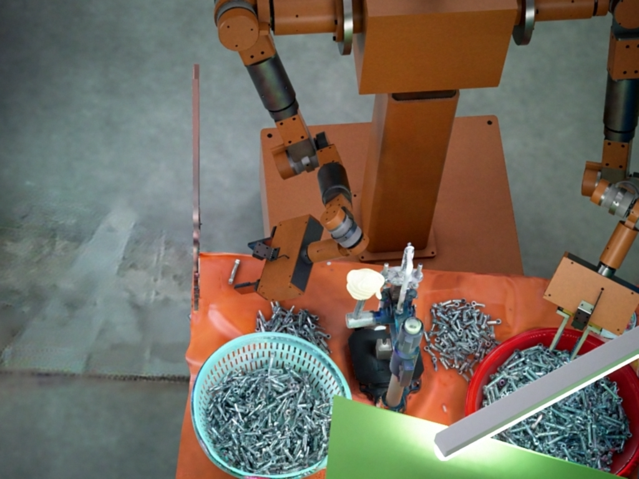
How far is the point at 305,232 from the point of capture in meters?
3.396

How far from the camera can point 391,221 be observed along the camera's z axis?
12.766 ft

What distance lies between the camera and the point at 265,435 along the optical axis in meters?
3.361

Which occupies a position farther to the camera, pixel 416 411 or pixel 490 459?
pixel 416 411

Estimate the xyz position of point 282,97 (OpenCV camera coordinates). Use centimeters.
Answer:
(-7.1, -27.1, 342.1)

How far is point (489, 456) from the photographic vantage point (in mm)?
2638

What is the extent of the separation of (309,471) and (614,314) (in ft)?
2.036

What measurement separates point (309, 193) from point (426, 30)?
938 millimetres

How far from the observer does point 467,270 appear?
158.26 inches

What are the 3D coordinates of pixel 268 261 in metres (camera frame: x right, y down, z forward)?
(-0.097, 0.042, 3.424)

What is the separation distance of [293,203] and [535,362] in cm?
90.5

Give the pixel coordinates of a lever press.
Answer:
(389,388)

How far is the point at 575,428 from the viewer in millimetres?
3320

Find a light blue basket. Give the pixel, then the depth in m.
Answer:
(196,401), 3.300 m

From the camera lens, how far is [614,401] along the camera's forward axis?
11.014ft

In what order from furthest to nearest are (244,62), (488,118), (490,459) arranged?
(488,118) > (244,62) > (490,459)

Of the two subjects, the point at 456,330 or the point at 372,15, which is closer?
the point at 372,15

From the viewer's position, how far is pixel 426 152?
3639 millimetres

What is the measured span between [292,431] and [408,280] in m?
0.452
